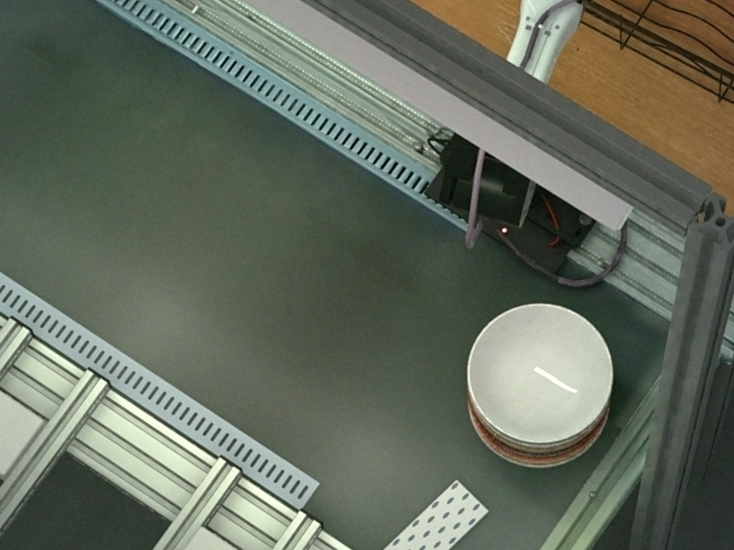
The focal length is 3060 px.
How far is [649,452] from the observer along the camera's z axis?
320.7 centimetres

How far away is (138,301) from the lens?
359.9cm

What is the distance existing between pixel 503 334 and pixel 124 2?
0.674 m

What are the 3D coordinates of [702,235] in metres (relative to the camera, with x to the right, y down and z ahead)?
(0.277, -0.032, 2.528)

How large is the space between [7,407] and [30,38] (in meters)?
0.480

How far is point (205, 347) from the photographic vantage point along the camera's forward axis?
3.577 metres

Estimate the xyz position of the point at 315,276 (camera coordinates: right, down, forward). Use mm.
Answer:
(-60, 2, 3600)

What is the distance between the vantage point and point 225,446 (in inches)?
139.24

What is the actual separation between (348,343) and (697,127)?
489 millimetres

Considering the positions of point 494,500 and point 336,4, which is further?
point 494,500

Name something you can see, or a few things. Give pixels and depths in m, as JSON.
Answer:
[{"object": "flat rectangular slab", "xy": [443, 522], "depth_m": 3.498}]

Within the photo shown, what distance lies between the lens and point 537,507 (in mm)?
3503

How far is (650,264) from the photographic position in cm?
359.1

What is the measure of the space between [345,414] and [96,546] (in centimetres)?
84.8

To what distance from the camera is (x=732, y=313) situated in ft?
11.700

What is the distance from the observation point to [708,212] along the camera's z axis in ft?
8.414

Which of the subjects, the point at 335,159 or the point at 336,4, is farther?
the point at 335,159

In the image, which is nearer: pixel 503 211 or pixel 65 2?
pixel 503 211
